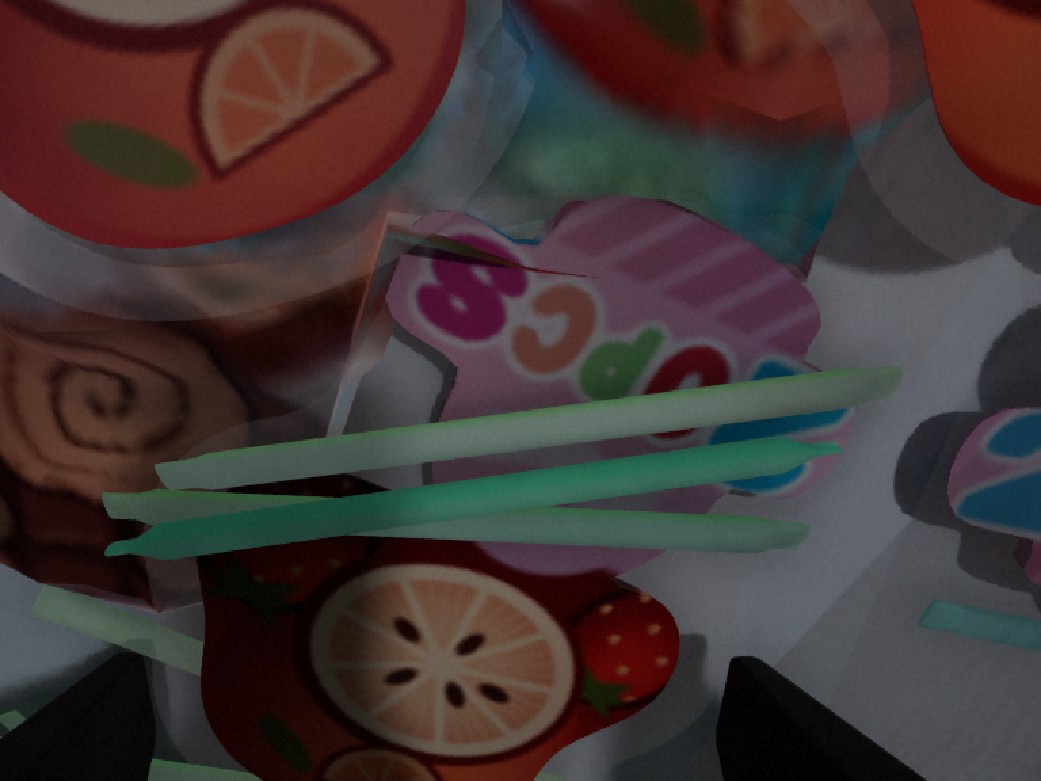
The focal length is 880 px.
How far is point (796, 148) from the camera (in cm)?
7.4
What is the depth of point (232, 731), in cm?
11.9
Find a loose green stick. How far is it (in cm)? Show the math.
Pixel: (473, 430)
Edges: (160, 479), (899, 381)
Size in pixels = √((899 - 160)² + (479 - 381)²) = 745 px
Real size ≈ 7.8 cm
Distance from the camera = focal length · real size / size in pixels = 880 · 7.8 / 745 = 9.2 cm
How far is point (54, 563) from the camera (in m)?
0.11
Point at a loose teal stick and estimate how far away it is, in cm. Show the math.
Pixel: (302, 522)
Edges: (105, 549), (840, 446)
Size in pixels = √((840 - 105)² + (549 - 446)²) = 742 px
Real size ≈ 7.8 cm
Distance from the camera = focal length · real size / size in pixels = 880 · 7.8 / 742 = 9.3 cm
